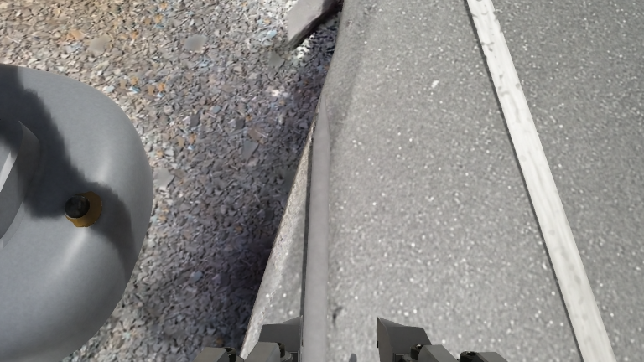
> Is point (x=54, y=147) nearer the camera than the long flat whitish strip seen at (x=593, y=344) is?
no
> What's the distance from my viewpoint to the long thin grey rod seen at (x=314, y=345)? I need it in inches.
9.6 in
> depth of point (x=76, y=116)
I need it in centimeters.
109.8 cm
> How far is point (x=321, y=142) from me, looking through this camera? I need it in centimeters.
28.6 cm
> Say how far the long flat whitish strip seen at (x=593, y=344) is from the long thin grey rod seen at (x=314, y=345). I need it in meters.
0.117 m
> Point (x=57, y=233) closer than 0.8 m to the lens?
no
